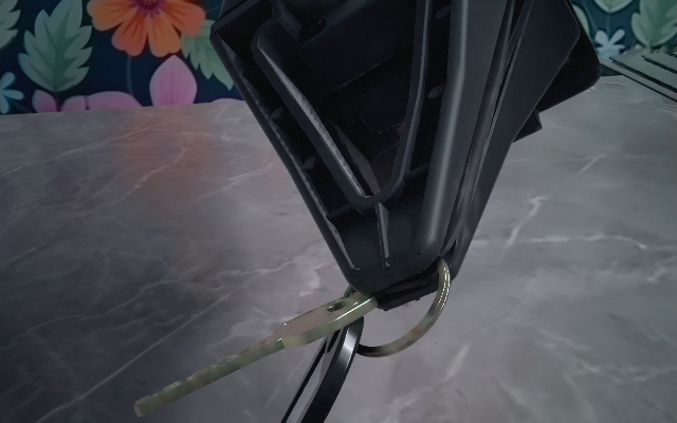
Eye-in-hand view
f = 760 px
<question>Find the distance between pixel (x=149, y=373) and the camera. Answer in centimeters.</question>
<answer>25.7 centimeters</answer>
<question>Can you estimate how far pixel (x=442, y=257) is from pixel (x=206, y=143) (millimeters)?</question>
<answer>366 millimeters</answer>
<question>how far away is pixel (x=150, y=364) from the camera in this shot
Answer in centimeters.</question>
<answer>26.2 centimeters</answer>
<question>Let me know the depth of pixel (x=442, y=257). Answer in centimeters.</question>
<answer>11.3 centimeters</answer>
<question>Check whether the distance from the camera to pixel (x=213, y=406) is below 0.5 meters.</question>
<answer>yes</answer>
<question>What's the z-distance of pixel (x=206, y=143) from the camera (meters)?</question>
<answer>0.463 meters</answer>
